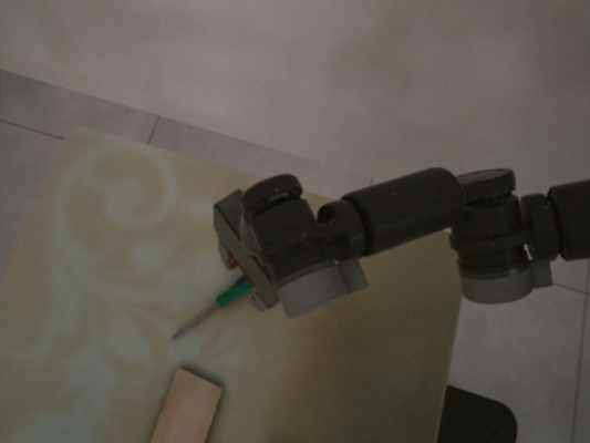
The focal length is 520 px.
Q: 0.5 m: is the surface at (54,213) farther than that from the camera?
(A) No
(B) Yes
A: B
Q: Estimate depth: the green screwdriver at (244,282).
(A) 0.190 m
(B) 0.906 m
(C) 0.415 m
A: B
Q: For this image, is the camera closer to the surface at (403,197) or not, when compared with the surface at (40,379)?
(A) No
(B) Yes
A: B
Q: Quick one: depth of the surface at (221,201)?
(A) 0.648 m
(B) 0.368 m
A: A
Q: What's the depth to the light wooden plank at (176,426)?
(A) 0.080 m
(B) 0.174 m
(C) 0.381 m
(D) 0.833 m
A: D
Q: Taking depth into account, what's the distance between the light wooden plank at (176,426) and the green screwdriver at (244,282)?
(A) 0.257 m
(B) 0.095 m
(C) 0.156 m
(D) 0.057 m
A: A
